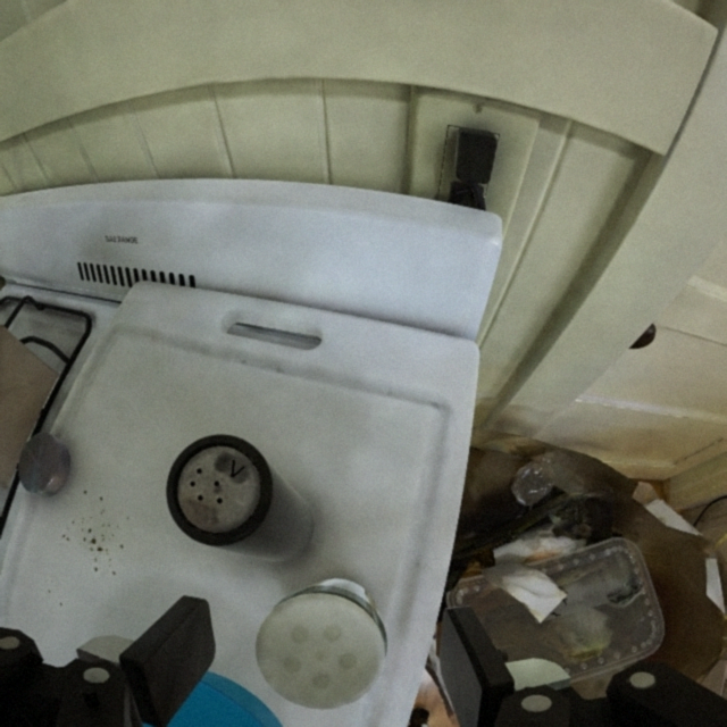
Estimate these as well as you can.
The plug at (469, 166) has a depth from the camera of 20.7 centimetres.
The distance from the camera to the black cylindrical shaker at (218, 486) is 11.1 centimetres.
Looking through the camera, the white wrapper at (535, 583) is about 31.3 centimetres away.
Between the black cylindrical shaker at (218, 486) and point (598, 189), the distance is 29.8 centimetres.
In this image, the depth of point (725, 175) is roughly 14.9 centimetres.
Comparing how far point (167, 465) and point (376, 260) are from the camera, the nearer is point (167, 465).
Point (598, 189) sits 22.1 centimetres from the camera.
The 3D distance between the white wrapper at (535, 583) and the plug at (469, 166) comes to 37.9 centimetres.
